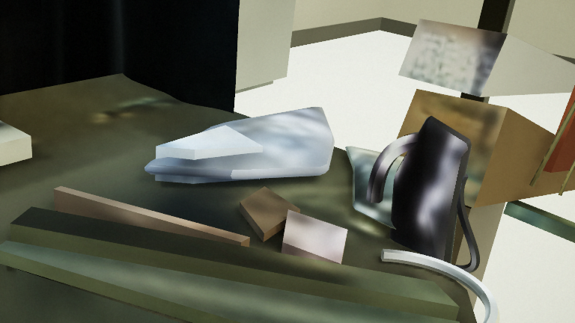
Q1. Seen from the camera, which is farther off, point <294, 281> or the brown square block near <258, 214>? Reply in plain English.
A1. The brown square block near <258, 214> is deeper.

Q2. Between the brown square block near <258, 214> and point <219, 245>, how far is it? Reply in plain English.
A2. 5.2 centimeters or so.

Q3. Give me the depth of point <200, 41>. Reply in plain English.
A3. 51.0 centimeters from the camera.

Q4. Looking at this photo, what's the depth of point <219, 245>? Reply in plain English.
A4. The camera is 29.9 centimeters from point <219, 245>.

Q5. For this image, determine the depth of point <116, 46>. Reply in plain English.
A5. Point <116, 46> sits about 61.3 centimeters away.

